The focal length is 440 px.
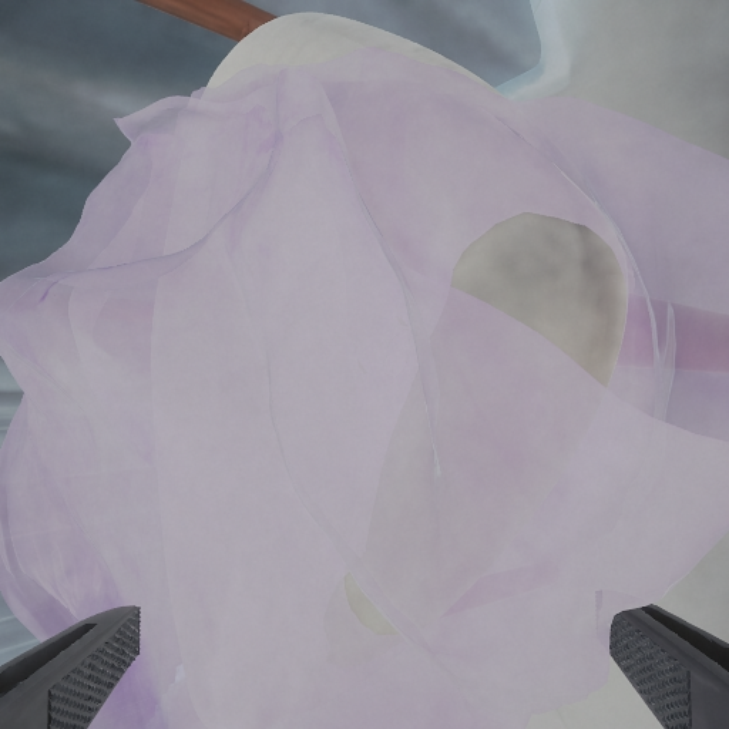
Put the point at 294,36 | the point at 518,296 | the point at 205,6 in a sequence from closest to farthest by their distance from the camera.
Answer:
the point at 518,296 < the point at 294,36 < the point at 205,6

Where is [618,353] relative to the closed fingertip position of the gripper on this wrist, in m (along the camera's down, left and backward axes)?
(-0.056, -0.058, -0.011)

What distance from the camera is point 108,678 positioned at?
79 millimetres

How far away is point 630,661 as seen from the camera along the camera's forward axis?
0.260 ft

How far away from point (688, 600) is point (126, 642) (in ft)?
1.803

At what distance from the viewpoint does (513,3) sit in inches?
20.50

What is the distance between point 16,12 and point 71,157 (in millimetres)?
146

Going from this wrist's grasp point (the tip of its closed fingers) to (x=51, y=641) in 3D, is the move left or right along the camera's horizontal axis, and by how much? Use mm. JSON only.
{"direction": "left", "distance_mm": 54}

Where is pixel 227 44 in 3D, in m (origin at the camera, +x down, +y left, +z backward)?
(-0.342, 0.147, -0.466)

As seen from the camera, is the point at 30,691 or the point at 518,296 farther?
the point at 518,296

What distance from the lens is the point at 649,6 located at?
1.552 ft

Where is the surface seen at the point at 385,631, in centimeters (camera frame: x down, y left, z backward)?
(9.0, -0.7, -14.6)

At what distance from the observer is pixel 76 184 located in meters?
0.500

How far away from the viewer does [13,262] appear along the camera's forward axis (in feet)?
1.503

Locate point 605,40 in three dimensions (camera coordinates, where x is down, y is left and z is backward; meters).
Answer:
(-0.380, -0.283, -0.510)

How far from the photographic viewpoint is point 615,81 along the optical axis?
0.501m

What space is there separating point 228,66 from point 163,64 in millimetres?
227

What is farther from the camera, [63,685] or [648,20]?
[648,20]

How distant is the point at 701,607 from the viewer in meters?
0.433

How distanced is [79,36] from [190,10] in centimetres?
13.3

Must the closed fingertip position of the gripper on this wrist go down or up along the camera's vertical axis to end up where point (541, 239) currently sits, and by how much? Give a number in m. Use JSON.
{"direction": "up", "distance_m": 0.080}

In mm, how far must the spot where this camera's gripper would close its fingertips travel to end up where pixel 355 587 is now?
60

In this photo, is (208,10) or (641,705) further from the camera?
(641,705)

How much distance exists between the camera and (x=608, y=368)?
9.6cm

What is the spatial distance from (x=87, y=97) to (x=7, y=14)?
7.0cm

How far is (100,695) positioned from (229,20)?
1.402 ft

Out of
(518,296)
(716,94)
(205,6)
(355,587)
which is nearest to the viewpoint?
(518,296)
